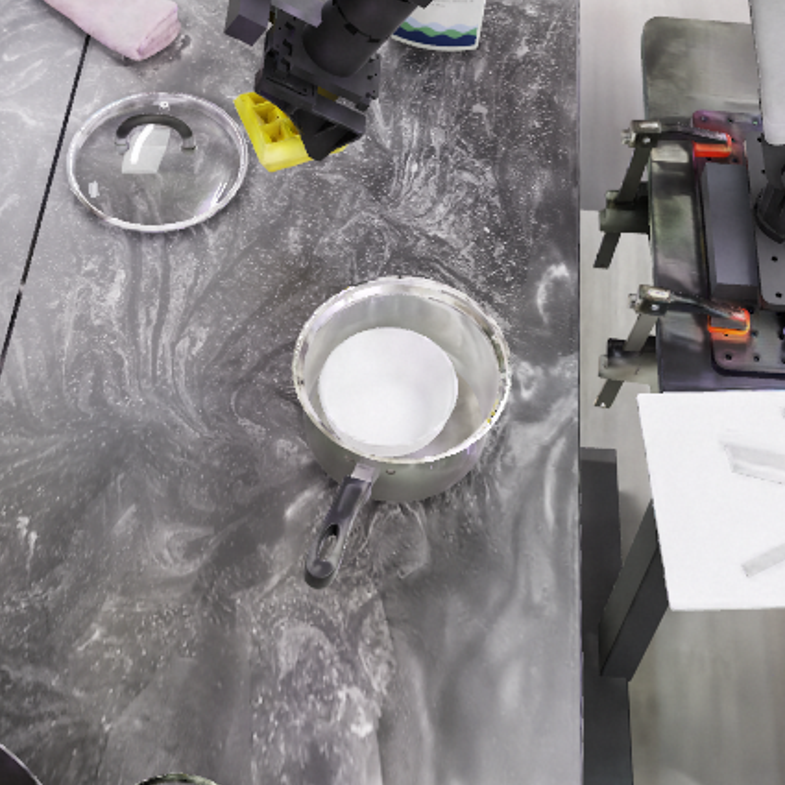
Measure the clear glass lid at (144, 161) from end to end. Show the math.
Real size ~ 16.9 cm
Endpoints: (66, 161), (247, 161)
Apparent size = 247 - 66 = 181 px
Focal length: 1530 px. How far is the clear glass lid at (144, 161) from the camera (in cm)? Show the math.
Distance = focal length * real size / apparent size = 1530 * 16.9 / 181 = 142.9 cm
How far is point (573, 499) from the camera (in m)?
1.295
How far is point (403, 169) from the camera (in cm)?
148.8
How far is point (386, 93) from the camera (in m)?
1.544
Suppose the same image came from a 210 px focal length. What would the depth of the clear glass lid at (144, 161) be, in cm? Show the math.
Distance = focal length * real size / apparent size = 210 * 16.9 / 181 = 19.6 cm
